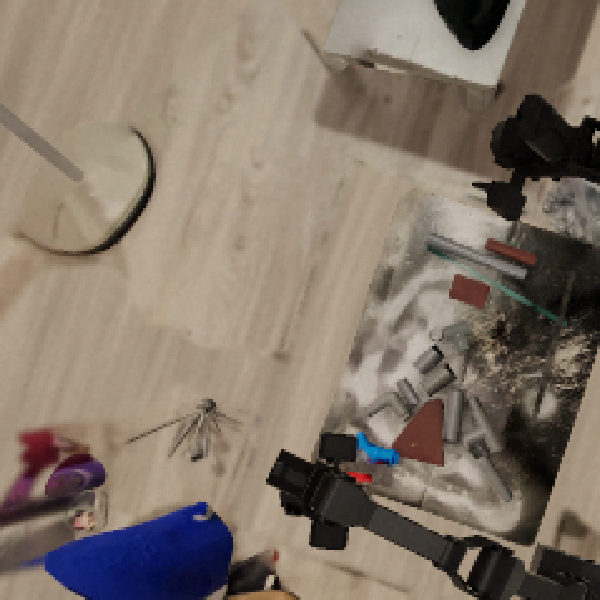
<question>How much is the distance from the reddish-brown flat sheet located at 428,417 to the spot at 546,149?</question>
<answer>0.60 m</answer>
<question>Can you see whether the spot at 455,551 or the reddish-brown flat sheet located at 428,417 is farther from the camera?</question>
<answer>the reddish-brown flat sheet located at 428,417</answer>
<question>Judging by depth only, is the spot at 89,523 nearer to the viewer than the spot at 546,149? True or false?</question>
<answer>false</answer>
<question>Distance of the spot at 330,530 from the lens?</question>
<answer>1.44 m</answer>
